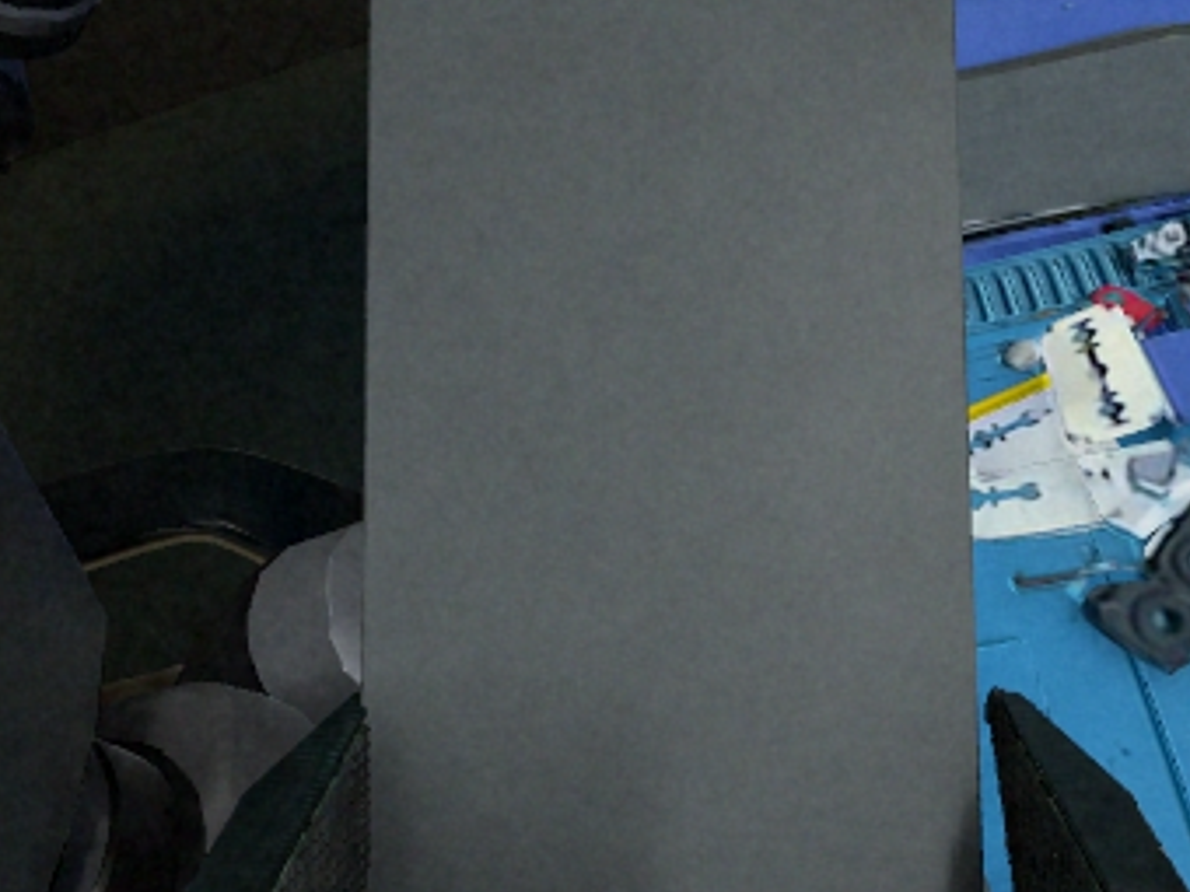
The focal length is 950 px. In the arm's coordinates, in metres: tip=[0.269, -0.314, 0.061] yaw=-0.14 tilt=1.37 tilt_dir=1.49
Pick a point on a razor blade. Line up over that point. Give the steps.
Razor blade: pixel (1086, 369)
Where the gripper would land: (820, 869)
Gap right in the image ≈ 0.076 m
Gap up in the image ≈ 0.113 m
Image right, in the arm's axes = (cos(yaw), sin(yaw)) = (cos(-0.14), sin(-0.14)) = (0.990, -0.140)
Image up, in the arm's axes = (-sin(yaw), cos(yaw)) = (0.140, 0.990)
Move = gap right · image right + gap up · image up = 0.076 · (0.990, -0.140) + 0.113 · (0.140, 0.990) = (0.091, 0.101) m
Goal = tip + move = (0.269, -0.314) + (0.091, 0.101) = (0.360, -0.213) m
Length of the move = √(0.091² + 0.101²) = 0.136 m
Lined up already (within 0.02 m)? 0.136 ≥ 0.02, so no
